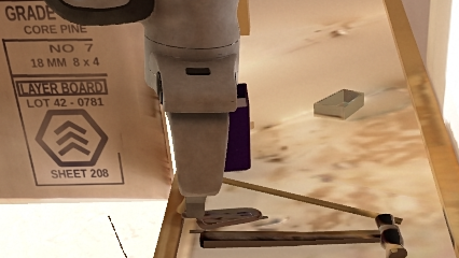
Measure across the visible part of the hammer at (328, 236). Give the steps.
Real span ≈ 23.8 cm
Endpoints: (199, 236), (402, 236)
Span in the image = 402 − 199 = 203 px
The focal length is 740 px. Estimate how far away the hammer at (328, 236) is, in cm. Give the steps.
Depth = focal length × real span / span in the image = 740 × 23.8 / 203 = 86.8 cm
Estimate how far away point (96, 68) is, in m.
1.033
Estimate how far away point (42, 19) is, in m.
0.994
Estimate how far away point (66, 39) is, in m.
1.009
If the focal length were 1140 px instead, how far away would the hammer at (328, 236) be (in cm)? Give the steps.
Depth = focal length × real span / span in the image = 1140 × 23.8 / 203 = 133.7 cm
